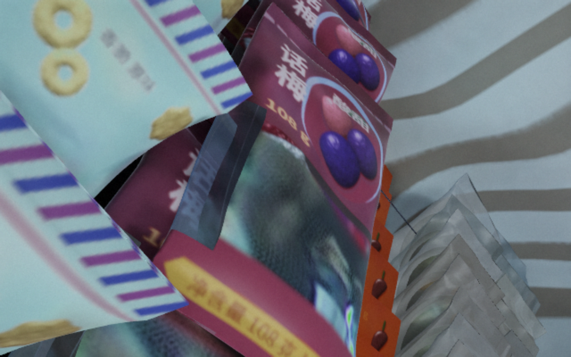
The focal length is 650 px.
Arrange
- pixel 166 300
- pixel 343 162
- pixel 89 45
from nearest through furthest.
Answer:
1. pixel 166 300
2. pixel 89 45
3. pixel 343 162

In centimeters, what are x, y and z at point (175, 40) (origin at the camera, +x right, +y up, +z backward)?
(-3.4, 4.2, -20.0)

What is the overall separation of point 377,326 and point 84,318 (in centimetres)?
31.4

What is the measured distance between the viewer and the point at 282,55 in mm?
275

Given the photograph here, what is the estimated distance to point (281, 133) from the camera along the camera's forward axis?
0.24m

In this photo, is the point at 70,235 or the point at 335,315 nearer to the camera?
the point at 70,235

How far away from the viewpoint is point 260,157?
230mm

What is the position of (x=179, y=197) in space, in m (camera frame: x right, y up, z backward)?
(-0.036, -0.007, -0.223)

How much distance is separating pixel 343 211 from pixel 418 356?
0.22 metres

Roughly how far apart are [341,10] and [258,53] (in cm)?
13.4

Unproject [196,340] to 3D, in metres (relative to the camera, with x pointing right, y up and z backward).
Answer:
(-0.027, -0.049, -0.199)

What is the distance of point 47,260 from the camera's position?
0.447ft

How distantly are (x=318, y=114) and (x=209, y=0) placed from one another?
66mm

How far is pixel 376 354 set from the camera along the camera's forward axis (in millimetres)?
415

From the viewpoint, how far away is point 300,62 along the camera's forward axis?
287 millimetres

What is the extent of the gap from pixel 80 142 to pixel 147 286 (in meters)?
0.06

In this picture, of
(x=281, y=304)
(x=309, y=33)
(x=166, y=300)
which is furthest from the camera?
(x=309, y=33)

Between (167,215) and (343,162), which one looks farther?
(343,162)

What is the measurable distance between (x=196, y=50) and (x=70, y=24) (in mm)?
42

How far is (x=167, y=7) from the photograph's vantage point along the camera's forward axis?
19.6cm

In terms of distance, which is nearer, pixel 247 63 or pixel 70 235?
pixel 70 235

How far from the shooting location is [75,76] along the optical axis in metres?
0.18

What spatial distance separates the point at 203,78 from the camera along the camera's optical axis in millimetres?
210
